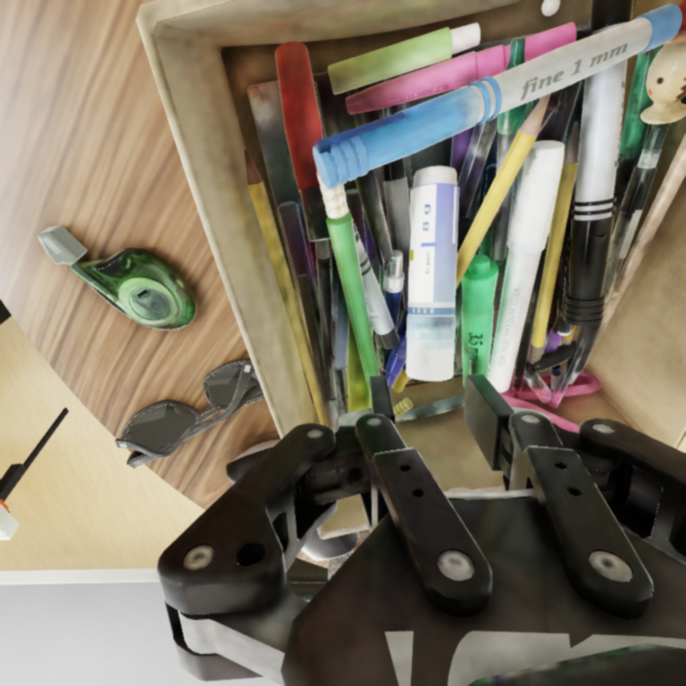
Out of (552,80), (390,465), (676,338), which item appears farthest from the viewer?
(676,338)

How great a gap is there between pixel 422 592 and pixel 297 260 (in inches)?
6.74

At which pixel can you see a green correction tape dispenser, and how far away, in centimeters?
[157, 296], 22.9 centimeters

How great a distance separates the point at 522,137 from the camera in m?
0.148

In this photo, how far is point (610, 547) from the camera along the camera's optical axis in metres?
0.069

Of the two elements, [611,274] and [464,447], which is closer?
[611,274]

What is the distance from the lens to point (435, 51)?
0.145 meters

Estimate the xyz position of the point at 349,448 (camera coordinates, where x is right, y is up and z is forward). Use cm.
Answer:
(0.2, -3.2, 11.8)

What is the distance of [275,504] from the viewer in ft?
0.304

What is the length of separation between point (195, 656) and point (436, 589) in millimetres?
50

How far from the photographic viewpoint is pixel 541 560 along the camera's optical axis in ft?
0.242

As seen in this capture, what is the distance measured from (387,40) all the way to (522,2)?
0.063m

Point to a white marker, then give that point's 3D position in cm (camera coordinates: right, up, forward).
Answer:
(538, 188), at (8.3, 6.6, 16.6)

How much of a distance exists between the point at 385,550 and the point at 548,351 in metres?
0.201

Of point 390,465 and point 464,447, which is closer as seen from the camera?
point 390,465

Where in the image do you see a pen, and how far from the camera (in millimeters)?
(627, 231), 189 millimeters

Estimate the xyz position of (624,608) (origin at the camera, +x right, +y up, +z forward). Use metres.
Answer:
(0.044, -0.041, 0.061)

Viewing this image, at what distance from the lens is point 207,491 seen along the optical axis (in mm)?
349

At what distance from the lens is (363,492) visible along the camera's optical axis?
0.397ft

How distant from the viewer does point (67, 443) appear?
1588 mm

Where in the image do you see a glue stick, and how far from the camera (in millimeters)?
(433,243), 175 millimeters
